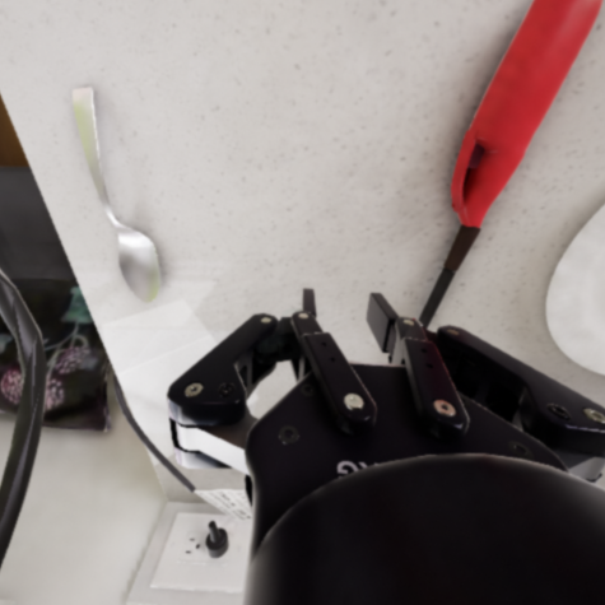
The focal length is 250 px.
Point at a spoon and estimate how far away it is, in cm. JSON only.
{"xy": [131, 246], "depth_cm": 23.0}
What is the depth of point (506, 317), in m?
0.241
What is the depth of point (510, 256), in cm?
21.7
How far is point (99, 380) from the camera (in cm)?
55.9
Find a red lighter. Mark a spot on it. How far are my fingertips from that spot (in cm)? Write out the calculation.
Where the fingertips would meet: at (341, 304), depth ~ 17.0 cm
Red lighter: at (557, 26), depth ~ 13.7 cm
Ahead = object depth - fingertip depth = 13.7 - 17.0 = -3.3 cm
Right of the fingertips ~ 11.5 cm
Down from the fingertips ~ -15.8 cm
Distance = sqrt(ahead**2 + right**2 + down**2) = sqrt((-3.3)**2 + 11.5**2 + (-15.8)**2) = 19.8 cm
